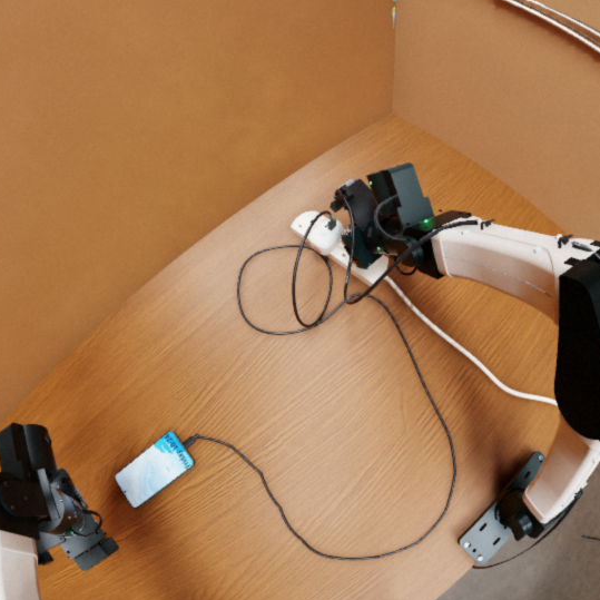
<question>Need depth of the white charger plug adapter at x=325, y=246 from the camera. Give it in centimetres.</question>
<answer>58.6</answer>
<question>Which sits in front relative to the camera, the point at x=223, y=444 or the point at x=234, y=258?</question>
<answer>point at x=223, y=444</answer>
<question>Could you estimate how far the phone at x=163, y=454 is from the camera? Give it in centimetres.</question>
<answer>50.5</answer>
<question>need distance the white charger plug adapter at x=325, y=246 to the phone at x=163, y=454
Give it in centimetres.</question>
<answer>46.1</answer>
<question>Which sits further from the lens, the point at x=464, y=540 or the point at x=21, y=96?</question>
<answer>point at x=464, y=540</answer>
<question>Does the point at x=85, y=155 fall at a range of less than 82 cm from the camera?</question>
<answer>Yes</answer>
<question>Of the point at x=12, y=266 and the point at x=410, y=127, which is a longer way from the camera?</question>
<answer>point at x=410, y=127</answer>
